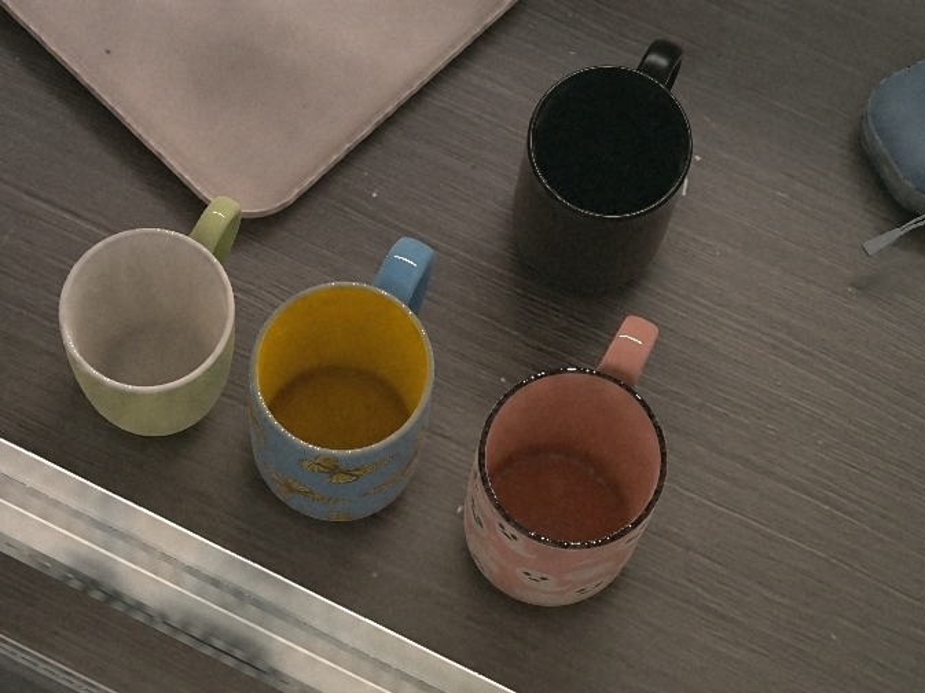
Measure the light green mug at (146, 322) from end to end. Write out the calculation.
True size ≈ 10.4 cm
Edge pixels: (140, 434), (152, 228)
Apparent size = √((152 - 140)² + (434 - 228)²) = 206 px
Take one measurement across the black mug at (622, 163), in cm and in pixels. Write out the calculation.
True size ≈ 7.9 cm
Edge pixels: (525, 143), (685, 177)
Apparent size = √((685 - 525)² + (177 - 143)²) = 164 px
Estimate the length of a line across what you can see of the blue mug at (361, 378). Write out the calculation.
True size ≈ 8.5 cm
Edge pixels: (250, 377), (434, 379)
Apparent size = √((434 - 250)² + (379 - 377)²) = 184 px
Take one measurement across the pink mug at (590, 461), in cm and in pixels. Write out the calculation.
True size ≈ 8.7 cm
Edge pixels: (481, 434), (664, 480)
Apparent size = √((664 - 481)² + (480 - 434)²) = 189 px
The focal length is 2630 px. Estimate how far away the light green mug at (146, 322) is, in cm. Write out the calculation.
Depth = focal length · true size / apparent size = 2630 · 10.4 / 206 = 132.8 cm
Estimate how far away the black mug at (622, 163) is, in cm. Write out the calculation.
Depth = focal length · true size / apparent size = 2630 · 7.9 / 164 = 126.7 cm
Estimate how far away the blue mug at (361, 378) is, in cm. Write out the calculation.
Depth = focal length · true size / apparent size = 2630 · 8.5 / 184 = 121.5 cm
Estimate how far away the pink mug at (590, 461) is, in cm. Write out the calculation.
Depth = focal length · true size / apparent size = 2630 · 8.7 / 189 = 121.1 cm
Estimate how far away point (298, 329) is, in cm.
126.6
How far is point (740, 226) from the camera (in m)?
1.37
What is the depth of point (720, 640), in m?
1.30
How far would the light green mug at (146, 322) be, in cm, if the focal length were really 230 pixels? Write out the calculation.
Depth = focal length · true size / apparent size = 230 · 10.4 / 206 = 11.6 cm
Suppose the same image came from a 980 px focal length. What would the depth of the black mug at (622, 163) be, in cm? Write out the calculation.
Depth = focal length · true size / apparent size = 980 · 7.9 / 164 = 47.2 cm
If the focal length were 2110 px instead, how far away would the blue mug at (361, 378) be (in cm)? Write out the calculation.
Depth = focal length · true size / apparent size = 2110 · 8.5 / 184 = 97.5 cm
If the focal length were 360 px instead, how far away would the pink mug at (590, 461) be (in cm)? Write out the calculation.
Depth = focal length · true size / apparent size = 360 · 8.7 / 189 = 16.6 cm
